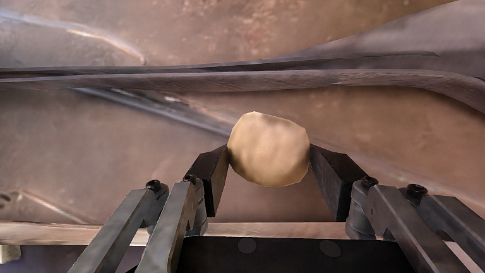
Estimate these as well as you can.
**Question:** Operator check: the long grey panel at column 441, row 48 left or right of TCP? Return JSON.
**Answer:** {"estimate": "right"}

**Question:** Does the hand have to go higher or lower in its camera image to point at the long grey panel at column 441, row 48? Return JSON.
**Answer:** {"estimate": "up"}

